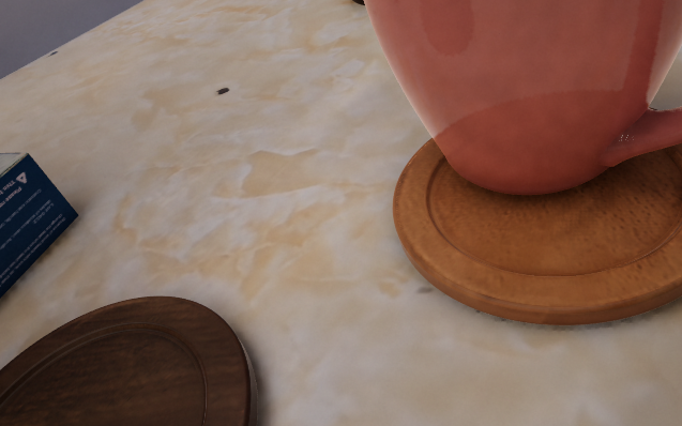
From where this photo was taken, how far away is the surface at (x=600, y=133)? 4.9 inches
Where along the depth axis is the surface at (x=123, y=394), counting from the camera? 5.5 inches
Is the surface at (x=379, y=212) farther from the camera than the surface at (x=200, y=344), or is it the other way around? the surface at (x=379, y=212)
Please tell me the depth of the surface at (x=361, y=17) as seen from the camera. 11.9 inches
